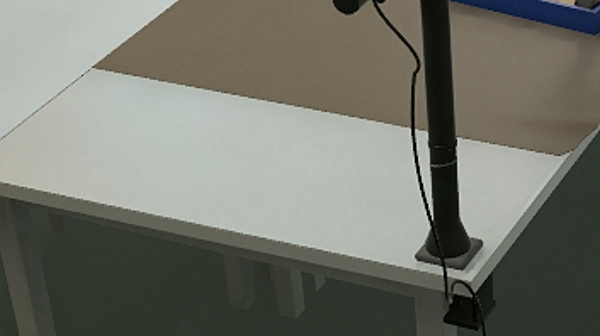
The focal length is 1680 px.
How far off is the surface at <160, 146> from whoever took this picture? Tell me briefly. Looks like 2.43 m.
Which is closest to the camera between the surface at <408, 214> and the surface at <111, 107>? Answer in a sentence. The surface at <408, 214> is in front.
how far is it the surface at <408, 214> to the surface at <160, 146>
Tell me briefly. About 0.42 m apart.
Hey, which is nearer the camera, the surface at <250, 274> or the surface at <189, 224>? Answer in a sentence. It looks like the surface at <189, 224> is nearer.
What's the depth of the surface at <434, 28> in this frame? Tell me briefly. Estimated at 1.94 m.
Give the depth of the surface at <196, 192> relative to the camera. Tell me briefly. 2.31 m, roughly.
For the log: distance between the surface at <250, 274> and the surface at <189, 224>? Answer in a sentence. I get 1.11 m.
